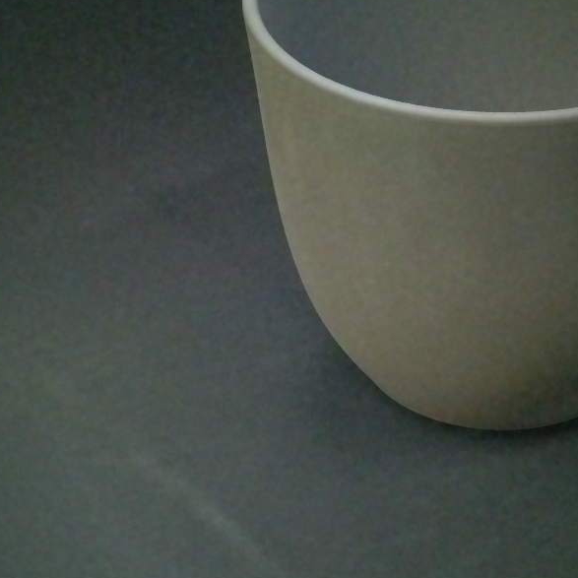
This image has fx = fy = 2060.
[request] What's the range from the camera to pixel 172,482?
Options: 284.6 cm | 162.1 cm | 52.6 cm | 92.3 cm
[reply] 52.6 cm
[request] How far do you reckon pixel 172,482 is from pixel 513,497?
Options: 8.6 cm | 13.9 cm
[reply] 8.6 cm
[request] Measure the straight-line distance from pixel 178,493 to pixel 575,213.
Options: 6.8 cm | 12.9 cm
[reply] 12.9 cm
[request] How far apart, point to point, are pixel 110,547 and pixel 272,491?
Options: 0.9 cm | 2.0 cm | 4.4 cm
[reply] 4.4 cm
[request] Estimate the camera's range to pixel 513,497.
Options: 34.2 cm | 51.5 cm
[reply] 51.5 cm
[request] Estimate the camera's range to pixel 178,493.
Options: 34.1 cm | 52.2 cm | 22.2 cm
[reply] 52.2 cm
